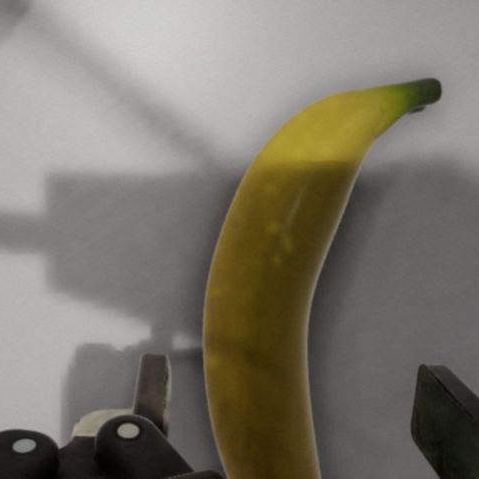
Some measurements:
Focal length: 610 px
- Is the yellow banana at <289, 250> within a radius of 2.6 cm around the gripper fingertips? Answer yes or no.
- No.
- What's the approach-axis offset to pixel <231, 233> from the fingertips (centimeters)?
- 3.4 cm.
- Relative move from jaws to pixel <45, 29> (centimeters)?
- Left: 7.5 cm, up: 9.8 cm and forward: 6.2 cm.
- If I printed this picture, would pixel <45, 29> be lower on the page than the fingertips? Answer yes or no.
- No.
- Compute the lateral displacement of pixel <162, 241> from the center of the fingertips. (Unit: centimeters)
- Left: 3.5 cm.
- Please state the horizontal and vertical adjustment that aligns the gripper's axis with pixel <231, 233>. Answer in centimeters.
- Left: 1.3 cm and up: 3.4 cm.
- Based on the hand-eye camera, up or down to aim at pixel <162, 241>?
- Up.
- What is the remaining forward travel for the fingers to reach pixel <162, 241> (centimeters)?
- 6.1 cm.
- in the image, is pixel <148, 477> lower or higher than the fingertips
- Lower.
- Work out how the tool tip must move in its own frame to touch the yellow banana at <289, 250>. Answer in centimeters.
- Right: 0.4 cm, up: 3.1 cm and forward: 2.3 cm.
